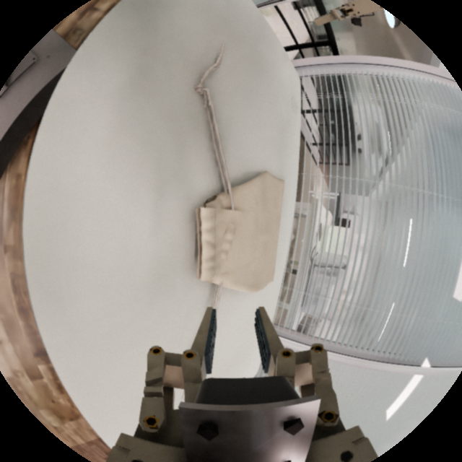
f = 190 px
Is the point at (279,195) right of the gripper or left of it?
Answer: That's right.
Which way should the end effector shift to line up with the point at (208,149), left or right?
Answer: Left for the point at (208,149).
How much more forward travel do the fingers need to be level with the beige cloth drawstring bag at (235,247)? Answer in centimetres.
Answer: 13 centimetres in the pointing direction.
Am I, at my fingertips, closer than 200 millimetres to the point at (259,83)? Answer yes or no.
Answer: No
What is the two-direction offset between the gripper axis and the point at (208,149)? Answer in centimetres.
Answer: To line the gripper up with the point at (208,149) in its own frame, it should move 3 centimetres left and 17 centimetres up.
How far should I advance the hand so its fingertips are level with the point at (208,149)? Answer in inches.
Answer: Something like 4 inches.
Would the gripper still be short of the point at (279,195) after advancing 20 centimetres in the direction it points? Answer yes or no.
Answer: Yes
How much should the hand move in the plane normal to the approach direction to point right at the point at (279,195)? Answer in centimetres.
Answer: It's 11 centimetres right and 12 centimetres up in the gripper's frame.
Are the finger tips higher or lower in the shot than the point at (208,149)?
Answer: The finger tips are lower in the shot.
